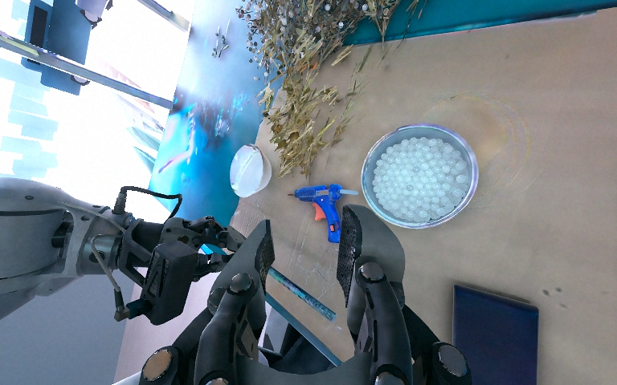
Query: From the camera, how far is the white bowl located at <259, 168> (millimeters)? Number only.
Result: 502
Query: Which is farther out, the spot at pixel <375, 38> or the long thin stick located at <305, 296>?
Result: spot at pixel <375, 38>
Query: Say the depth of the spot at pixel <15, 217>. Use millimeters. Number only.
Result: 190
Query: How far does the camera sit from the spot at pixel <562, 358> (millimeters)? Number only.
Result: 204
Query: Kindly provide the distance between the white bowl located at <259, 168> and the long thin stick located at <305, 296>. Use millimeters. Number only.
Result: 332
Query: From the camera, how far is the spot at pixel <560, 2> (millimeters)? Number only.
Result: 233
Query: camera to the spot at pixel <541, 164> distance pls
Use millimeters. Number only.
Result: 224
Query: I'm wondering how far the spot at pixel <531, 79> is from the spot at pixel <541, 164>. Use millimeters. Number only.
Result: 100
